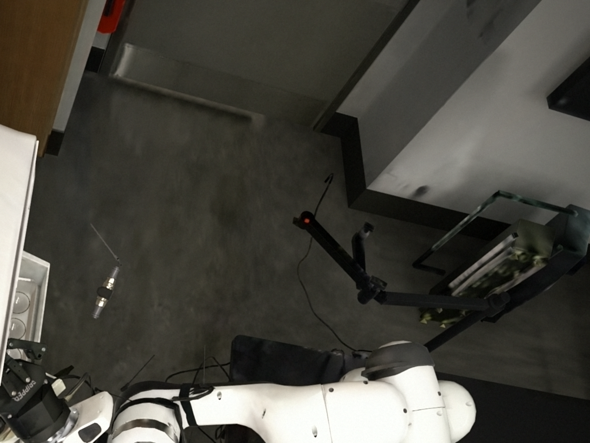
(1) What distance separates the spot at pixel (87, 13) from the camera in cm? Digits only.
Solution: 242
(2) Of the spot at pixel (261, 349) and the spot at pixel (208, 360), which is a longer way from the camera?
Solution: spot at pixel (208, 360)
(3) Distance between the spot at pixel (20, 128) and the spot at pixel (369, 428) please
(in cm) Digits only.
Solution: 213
(4) The spot at pixel (37, 70) is how far from the camera in cm? Digits only.
Solution: 255
(5) Which one is closer up, the spot at pixel (329, 185) or the spot at pixel (369, 428)?
Solution: spot at pixel (369, 428)
(6) The spot at pixel (208, 360) from the spot at pixel (87, 13), distance in cm? Digits only.
Solution: 126
